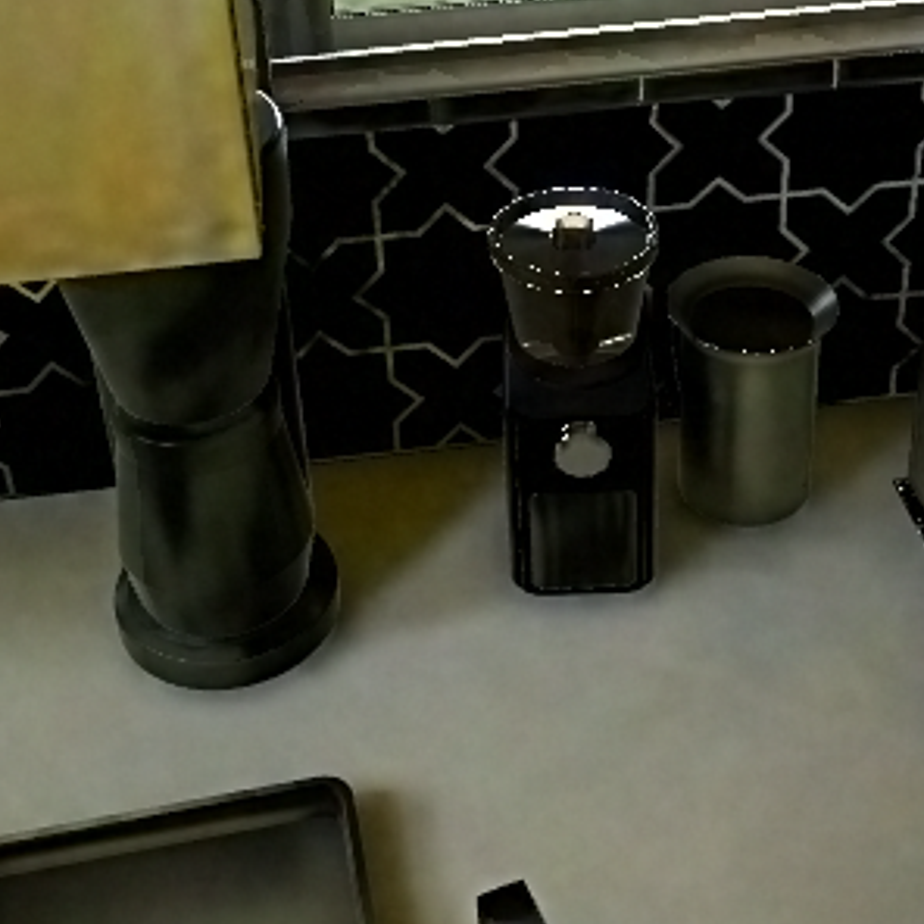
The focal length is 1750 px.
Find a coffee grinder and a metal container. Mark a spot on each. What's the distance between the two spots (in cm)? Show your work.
Coffee grinder: pixel (588, 357), depth ≈ 126.2 cm
Metal container: pixel (747, 429), depth ≈ 133.2 cm
Difference across the image ≈ 13.8 cm
Depth difference = 133.2 - 126.2 = 7.0 cm
Total distance = √(difference across the image² + depth difference²) = √(13.8² + 7.0²) = 15.5 cm
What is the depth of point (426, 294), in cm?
140.0
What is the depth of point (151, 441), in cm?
117.2
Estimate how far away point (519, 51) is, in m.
1.362
